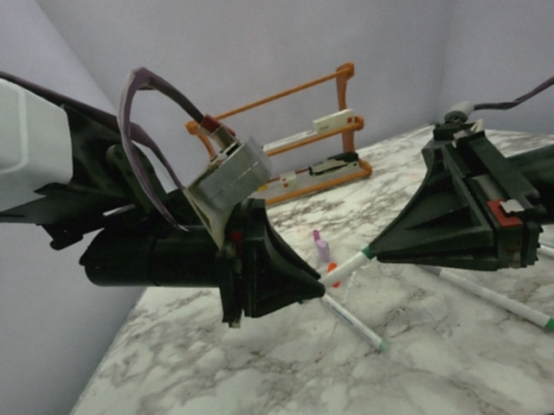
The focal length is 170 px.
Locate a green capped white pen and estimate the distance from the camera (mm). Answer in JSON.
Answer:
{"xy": [331, 280], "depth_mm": 184}

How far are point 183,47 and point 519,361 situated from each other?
3.066 feet

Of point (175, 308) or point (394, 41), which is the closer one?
point (175, 308)

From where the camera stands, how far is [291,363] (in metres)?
0.218

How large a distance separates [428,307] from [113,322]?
59.7 cm

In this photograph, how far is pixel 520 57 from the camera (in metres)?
0.479

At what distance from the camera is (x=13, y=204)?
93 millimetres

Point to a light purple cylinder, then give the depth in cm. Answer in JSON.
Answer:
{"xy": [321, 248], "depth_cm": 30.5}

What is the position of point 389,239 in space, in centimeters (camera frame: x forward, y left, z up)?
(16.3, -10.8, -3.1)

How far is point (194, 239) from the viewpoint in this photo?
143mm

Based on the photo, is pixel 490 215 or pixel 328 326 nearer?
pixel 490 215

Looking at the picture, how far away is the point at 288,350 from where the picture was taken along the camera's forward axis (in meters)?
0.230

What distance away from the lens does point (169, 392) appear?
23.1cm

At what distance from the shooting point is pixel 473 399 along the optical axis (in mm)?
158

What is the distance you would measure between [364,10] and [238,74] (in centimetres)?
45.7

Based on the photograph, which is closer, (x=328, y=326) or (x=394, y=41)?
(x=328, y=326)

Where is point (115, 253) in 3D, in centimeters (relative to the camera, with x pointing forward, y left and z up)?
(13.3, 12.7, -3.7)

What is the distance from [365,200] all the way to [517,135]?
0.489m

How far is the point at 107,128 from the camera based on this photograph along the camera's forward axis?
0.416 feet
